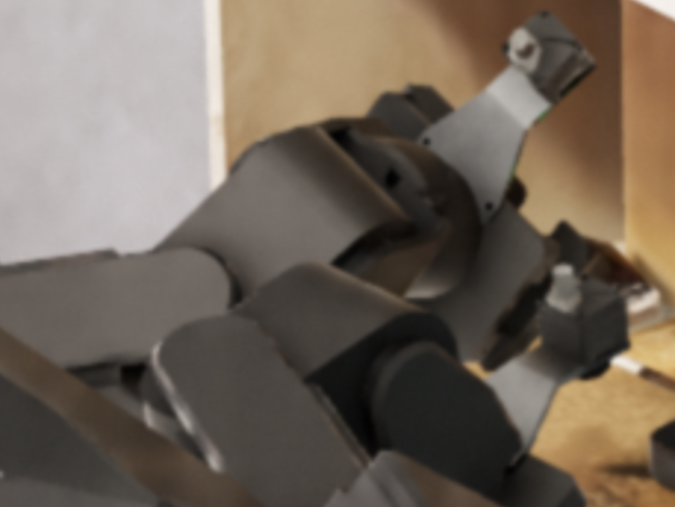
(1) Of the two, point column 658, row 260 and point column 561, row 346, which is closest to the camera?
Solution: point column 561, row 346
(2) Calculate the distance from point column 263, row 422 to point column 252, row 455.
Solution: 0.02 m
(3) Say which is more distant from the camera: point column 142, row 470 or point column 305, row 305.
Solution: point column 305, row 305
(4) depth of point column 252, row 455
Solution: 2.08 m
